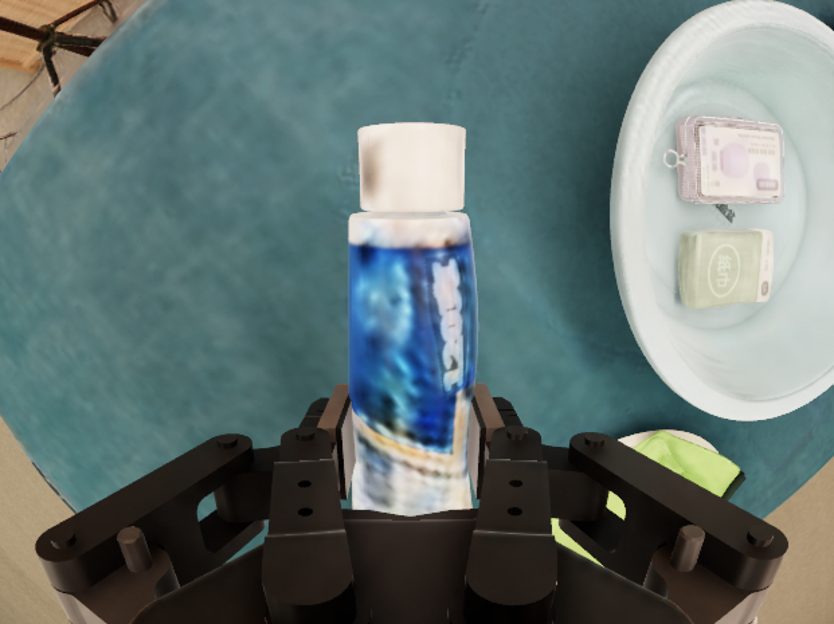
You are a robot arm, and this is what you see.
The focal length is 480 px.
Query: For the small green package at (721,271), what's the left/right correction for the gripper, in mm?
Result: right: 214
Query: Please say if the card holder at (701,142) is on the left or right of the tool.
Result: right
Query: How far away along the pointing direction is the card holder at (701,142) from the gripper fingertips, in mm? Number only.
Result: 131
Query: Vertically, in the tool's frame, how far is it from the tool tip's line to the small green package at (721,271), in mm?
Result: up: 34
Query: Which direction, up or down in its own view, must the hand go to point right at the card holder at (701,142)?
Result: up
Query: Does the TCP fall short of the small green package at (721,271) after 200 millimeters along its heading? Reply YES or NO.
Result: NO
